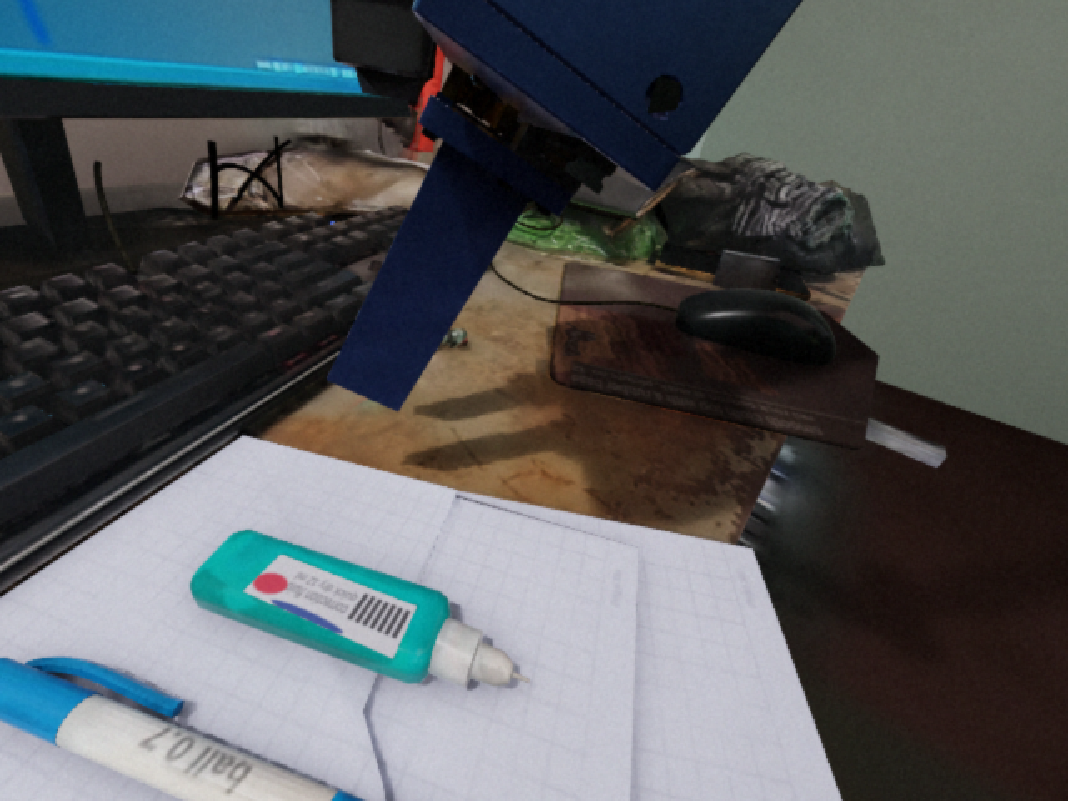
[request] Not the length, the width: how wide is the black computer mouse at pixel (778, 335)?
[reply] 1.9 inches.
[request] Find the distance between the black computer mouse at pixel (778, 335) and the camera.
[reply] 12.1 inches.
